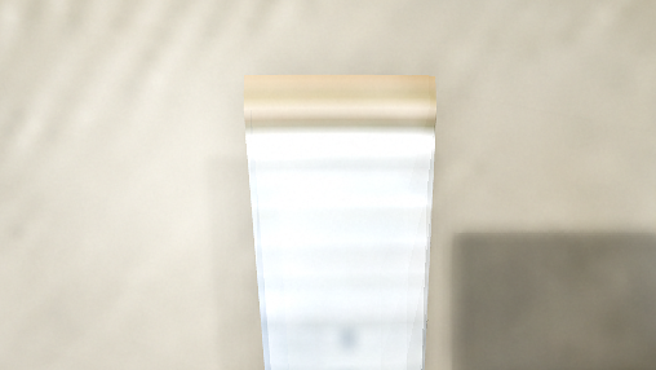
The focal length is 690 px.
> Can you tell if point (21,327) is more than 90 millimetres away from the camera?
Yes
> From where this photo was taken, how far away is point (490,113)?
161 millimetres
> Is it point (616,92) or point (310,100) that's closer to the camera?
Point (310,100)
> Please tell me the depth of point (302,31) as seen from the camera.
162 millimetres
